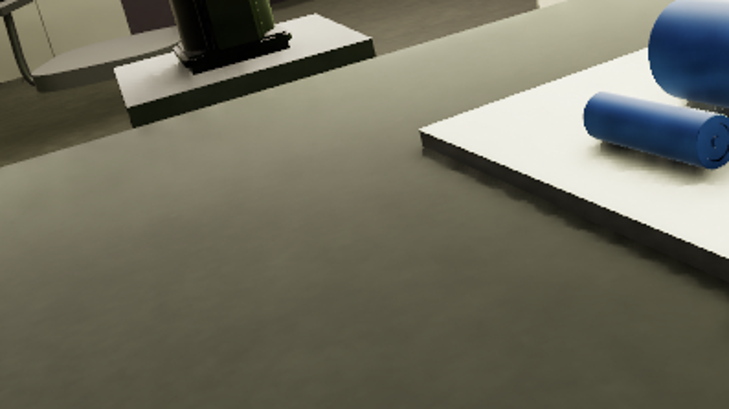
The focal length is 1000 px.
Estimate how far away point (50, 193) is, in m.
0.398
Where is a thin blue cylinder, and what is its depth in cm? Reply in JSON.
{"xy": [693, 129], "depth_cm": 26.2}
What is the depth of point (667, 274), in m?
0.230
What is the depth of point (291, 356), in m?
0.229
